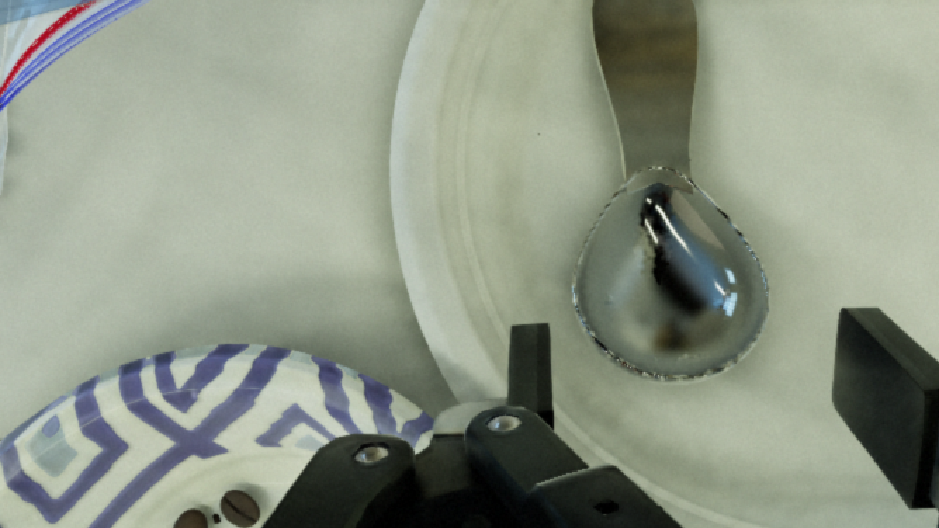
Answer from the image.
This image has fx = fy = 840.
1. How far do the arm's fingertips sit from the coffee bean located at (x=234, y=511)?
About 4.9 inches
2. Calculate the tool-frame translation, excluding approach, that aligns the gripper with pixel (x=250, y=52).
4.3 inches left and 2.0 inches up
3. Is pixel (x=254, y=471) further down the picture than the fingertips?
Yes
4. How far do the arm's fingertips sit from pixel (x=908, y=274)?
About 3.6 inches
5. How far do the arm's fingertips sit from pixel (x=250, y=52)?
About 6.1 inches
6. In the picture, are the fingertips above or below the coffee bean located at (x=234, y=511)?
Above
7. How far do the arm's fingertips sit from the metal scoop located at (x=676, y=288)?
About 2.1 inches
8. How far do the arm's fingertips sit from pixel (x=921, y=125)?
About 4.5 inches
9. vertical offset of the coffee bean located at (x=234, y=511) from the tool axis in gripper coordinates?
2.2 inches down
